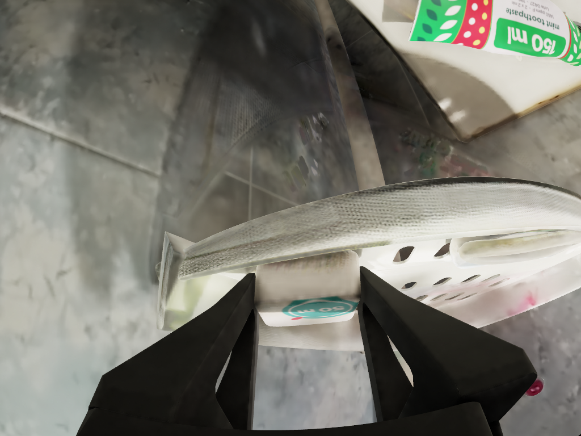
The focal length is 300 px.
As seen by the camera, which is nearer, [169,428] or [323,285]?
[169,428]

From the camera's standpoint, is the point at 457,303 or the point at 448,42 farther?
the point at 457,303

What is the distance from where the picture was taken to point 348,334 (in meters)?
0.189

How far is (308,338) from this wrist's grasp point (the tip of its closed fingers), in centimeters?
6.1

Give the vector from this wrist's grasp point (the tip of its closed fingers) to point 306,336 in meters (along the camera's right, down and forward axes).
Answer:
(0.003, 0.041, 0.042)

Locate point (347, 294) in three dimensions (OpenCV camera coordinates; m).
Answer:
(0.019, 0.026, 0.097)

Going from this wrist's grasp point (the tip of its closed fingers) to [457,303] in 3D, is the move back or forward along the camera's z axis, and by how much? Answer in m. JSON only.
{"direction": "forward", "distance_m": 0.081}

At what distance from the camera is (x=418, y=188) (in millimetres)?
96

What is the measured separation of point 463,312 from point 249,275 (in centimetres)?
17.6

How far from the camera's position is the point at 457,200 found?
0.091 m

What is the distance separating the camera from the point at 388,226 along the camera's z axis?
0.090 meters

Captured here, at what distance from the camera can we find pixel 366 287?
0.097 meters

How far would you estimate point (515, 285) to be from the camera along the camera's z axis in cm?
17.0

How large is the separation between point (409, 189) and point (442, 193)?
1.2cm

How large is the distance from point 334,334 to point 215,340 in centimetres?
13.2

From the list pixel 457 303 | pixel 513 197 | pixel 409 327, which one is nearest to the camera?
pixel 409 327

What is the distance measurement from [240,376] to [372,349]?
0.046 metres

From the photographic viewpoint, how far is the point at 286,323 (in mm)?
130

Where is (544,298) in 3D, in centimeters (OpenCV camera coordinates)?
(17.8, 5.6, 15.2)

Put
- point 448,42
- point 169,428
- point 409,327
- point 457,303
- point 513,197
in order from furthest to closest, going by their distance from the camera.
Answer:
1. point 457,303
2. point 448,42
3. point 513,197
4. point 409,327
5. point 169,428

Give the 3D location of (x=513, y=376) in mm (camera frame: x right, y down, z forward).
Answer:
(39, 28, 37)

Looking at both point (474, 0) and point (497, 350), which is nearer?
point (497, 350)

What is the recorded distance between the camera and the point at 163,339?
0.061 metres

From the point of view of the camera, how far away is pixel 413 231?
8.8 cm

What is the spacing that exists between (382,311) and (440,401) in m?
0.037

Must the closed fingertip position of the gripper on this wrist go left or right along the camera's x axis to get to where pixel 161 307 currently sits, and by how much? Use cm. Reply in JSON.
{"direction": "left", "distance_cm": 5.8}
